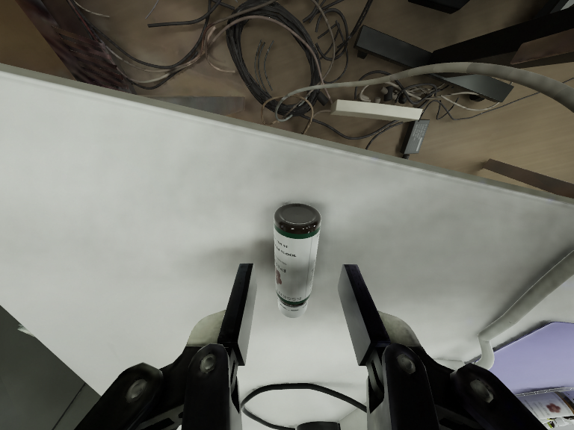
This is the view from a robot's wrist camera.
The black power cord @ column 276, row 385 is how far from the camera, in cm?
Approximately 25.8 cm.
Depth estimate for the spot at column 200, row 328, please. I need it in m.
Approximately 0.070 m.
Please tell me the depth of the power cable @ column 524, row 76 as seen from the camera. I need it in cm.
Approximately 14.4 cm.
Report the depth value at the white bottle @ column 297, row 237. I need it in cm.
Approximately 8.4 cm.
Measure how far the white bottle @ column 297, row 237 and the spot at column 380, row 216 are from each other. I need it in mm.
Approximately 56 mm.
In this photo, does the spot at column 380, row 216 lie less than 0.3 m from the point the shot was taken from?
Yes.
